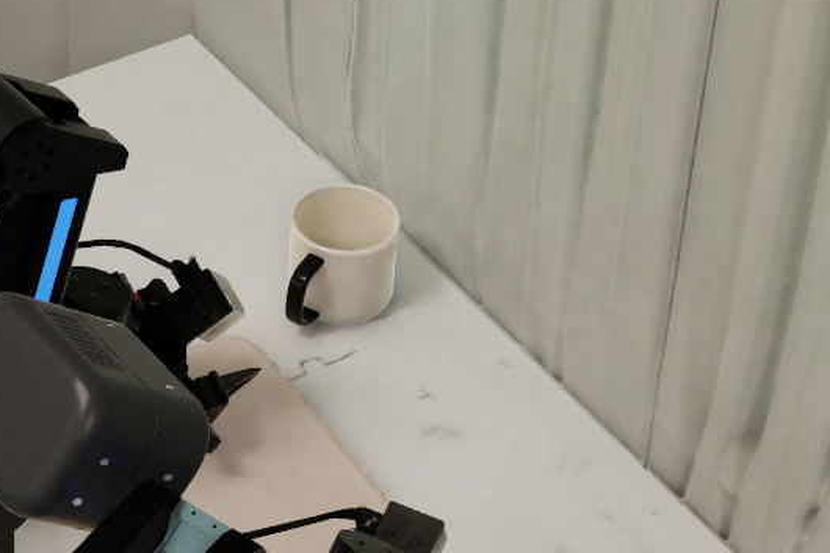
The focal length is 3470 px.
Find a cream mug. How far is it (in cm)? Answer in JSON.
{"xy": [359, 284], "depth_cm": 293.3}
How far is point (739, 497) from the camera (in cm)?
275.7
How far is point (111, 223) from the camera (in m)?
3.052
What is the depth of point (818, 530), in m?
2.668
